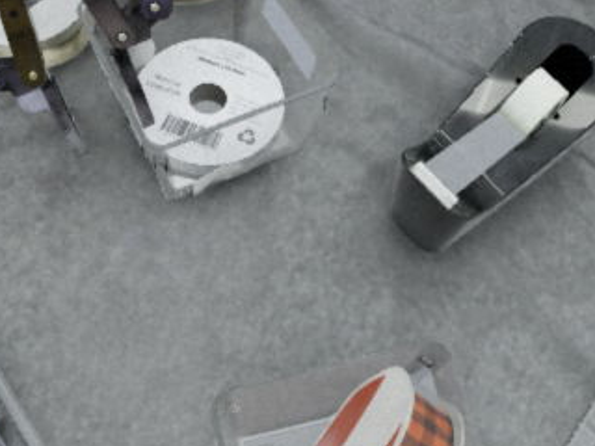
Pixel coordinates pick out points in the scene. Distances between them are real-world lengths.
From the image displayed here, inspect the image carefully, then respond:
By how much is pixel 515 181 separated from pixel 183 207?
172mm

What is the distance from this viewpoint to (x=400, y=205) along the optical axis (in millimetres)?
350

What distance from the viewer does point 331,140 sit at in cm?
39.1

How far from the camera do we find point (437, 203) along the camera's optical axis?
31.0cm

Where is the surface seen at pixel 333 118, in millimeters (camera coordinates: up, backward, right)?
(60, -399, 21)

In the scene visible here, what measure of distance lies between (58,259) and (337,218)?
0.148 meters

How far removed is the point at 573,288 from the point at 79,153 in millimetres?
273

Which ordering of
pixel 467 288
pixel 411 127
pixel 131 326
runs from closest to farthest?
pixel 131 326 → pixel 467 288 → pixel 411 127

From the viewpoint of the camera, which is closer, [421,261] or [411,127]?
[421,261]

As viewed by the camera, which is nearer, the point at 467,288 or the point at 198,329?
the point at 198,329

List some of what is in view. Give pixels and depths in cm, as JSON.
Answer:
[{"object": "clear holder", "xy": [287, 36], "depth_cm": 35.2}]

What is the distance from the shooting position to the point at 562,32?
0.369m

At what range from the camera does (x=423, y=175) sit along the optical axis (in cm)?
31.2

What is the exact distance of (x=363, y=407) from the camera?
283mm

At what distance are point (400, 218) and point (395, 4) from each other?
0.162 metres

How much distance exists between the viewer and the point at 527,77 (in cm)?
36.2

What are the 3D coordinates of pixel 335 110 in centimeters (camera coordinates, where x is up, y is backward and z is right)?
(6.4, -40.2, 2.3)

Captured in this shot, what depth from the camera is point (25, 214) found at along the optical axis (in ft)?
1.164
